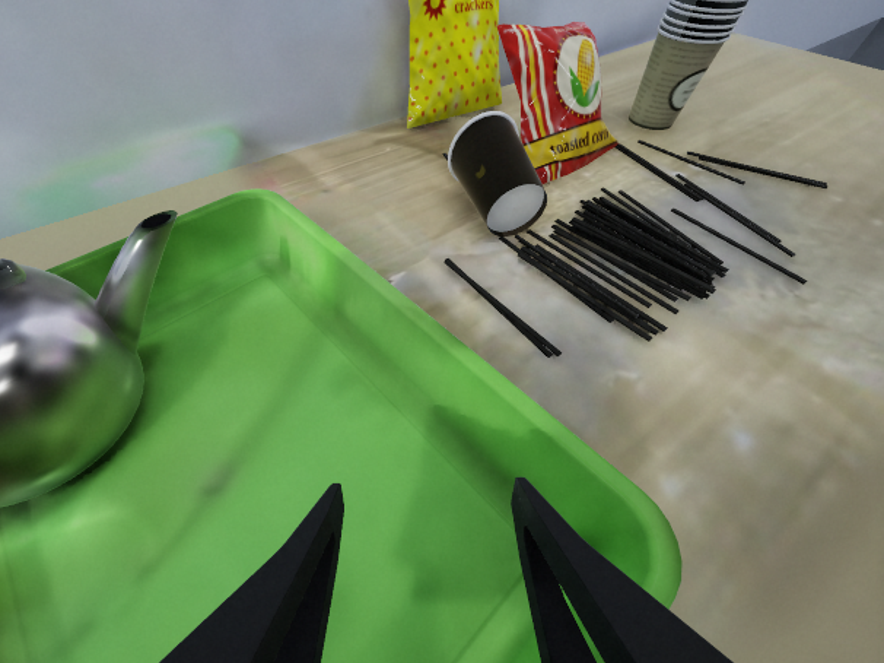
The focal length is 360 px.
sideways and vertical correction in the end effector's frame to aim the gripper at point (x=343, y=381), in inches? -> 2.1 in left, then 1.1 in down
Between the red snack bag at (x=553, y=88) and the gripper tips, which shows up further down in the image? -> the gripper tips
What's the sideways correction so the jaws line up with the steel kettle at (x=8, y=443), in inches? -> 7.1 in left
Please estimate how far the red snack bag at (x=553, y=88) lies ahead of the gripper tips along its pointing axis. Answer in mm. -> 342 mm
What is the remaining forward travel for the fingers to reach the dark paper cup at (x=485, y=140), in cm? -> 26.8 cm
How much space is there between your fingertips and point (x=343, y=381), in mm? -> 125 mm
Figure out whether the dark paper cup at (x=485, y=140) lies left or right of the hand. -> right
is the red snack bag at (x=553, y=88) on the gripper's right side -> yes
